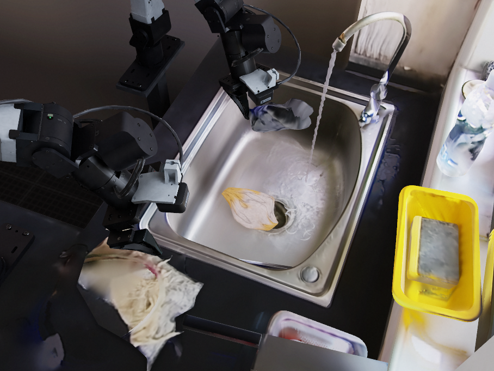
Jaw opening for the clear water bottle at (x=462, y=137)? Roughly is fine. Answer in a sentence. -> The width of the clear water bottle at (x=462, y=137) is 6 centimetres.
check: width of the sponge < 10 centimetres? Write 1 for yes and 0 for no. -> 1
Which sits closer to the camera, the tap spout or the yellow plastic basket, in this frame? Answer in a sentence. -> In this photo, of the tap spout and the yellow plastic basket, the one closer to the camera is the yellow plastic basket.
ok so the clear water bottle at (x=462, y=137) and the grey cloth at (x=273, y=115), which one is further away from the camera in this shot
Answer in a sentence. -> In terms of distance to the camera, between the clear water bottle at (x=462, y=137) and the grey cloth at (x=273, y=115) the larger belongs to the grey cloth.
